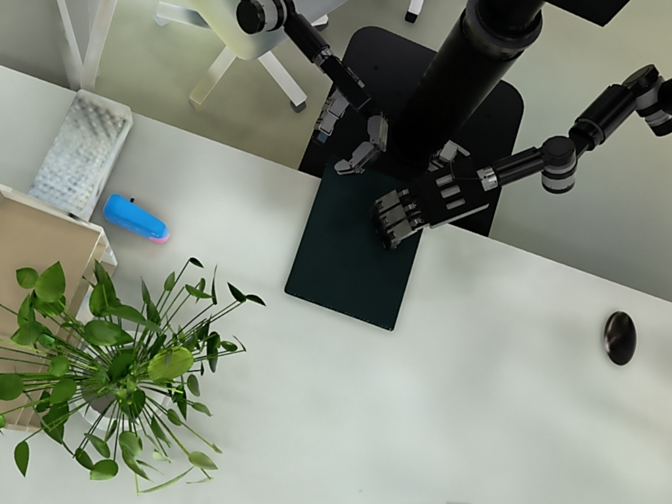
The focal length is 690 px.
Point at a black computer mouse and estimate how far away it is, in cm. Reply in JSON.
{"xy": [621, 340], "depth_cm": 149.8}
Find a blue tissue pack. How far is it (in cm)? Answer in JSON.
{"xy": [128, 212], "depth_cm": 132.4}
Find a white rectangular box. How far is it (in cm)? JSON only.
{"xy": [88, 167], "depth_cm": 134.1}
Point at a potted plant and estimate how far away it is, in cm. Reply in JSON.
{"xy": [132, 381], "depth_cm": 100.5}
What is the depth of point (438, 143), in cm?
183.4
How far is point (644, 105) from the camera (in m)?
1.409
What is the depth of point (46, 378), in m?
1.056
